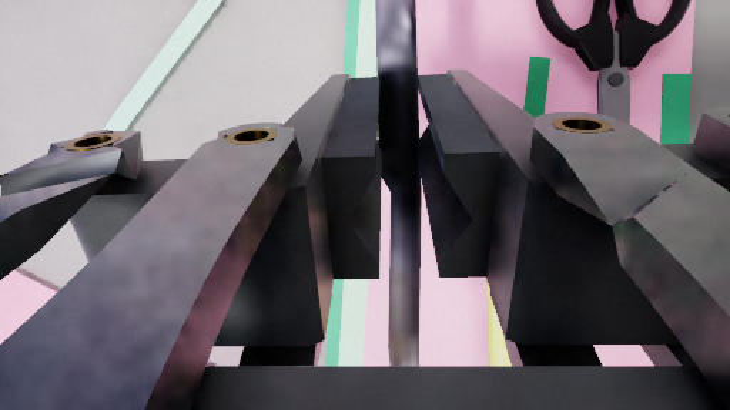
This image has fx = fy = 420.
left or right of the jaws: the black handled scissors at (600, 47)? right
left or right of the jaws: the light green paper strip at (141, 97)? left
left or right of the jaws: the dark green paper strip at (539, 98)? right
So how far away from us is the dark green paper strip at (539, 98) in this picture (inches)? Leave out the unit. 7.1
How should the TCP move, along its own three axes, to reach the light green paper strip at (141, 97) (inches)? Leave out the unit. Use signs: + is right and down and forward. (-4.5, 0.6, 3.3)
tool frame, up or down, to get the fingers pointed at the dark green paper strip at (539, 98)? down
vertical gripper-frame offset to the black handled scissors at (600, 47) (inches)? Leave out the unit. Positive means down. -0.3
